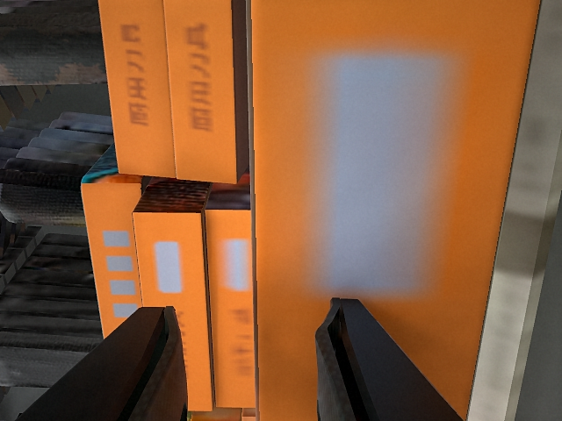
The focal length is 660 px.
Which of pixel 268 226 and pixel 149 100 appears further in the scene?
pixel 149 100

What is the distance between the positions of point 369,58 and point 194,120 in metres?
0.225

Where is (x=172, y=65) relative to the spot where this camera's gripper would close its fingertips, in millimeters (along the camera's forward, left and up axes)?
(193, 42, 79)

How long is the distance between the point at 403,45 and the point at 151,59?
0.749 feet

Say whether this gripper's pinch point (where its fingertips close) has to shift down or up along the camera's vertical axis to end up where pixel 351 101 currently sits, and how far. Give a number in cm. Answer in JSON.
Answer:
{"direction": "up", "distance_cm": 3.0}

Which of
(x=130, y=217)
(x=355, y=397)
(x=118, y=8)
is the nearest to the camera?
(x=355, y=397)

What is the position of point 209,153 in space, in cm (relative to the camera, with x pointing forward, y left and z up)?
(29.1, 3.1, 2.5)

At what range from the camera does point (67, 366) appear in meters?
0.496

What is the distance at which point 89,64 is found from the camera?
41.4 centimetres

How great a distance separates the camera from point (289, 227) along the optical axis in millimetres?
76

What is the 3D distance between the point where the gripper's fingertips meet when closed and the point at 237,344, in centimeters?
23.8

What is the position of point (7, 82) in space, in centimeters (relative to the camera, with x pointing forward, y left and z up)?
(42.5, 17.6, 8.2)

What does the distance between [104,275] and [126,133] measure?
0.074 m

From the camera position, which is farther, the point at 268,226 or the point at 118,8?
the point at 118,8

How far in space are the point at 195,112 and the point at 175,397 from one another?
228 mm

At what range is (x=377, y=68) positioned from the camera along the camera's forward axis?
0.220 ft

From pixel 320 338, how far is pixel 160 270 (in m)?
0.235

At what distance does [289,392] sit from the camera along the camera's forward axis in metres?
0.087

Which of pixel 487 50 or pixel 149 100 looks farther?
pixel 149 100

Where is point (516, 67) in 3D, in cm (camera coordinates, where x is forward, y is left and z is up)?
(6.7, -2.4, 1.4)

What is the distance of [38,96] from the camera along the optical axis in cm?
53.3

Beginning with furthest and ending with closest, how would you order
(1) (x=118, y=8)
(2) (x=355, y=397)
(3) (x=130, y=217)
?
1. (3) (x=130, y=217)
2. (1) (x=118, y=8)
3. (2) (x=355, y=397)

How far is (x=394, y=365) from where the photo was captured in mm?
60

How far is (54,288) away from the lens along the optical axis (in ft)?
1.829

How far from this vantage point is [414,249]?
0.077 metres

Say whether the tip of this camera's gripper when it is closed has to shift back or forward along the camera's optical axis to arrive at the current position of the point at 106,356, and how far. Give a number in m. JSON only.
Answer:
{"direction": "back", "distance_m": 0.019}

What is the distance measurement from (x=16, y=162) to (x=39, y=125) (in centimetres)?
11.6
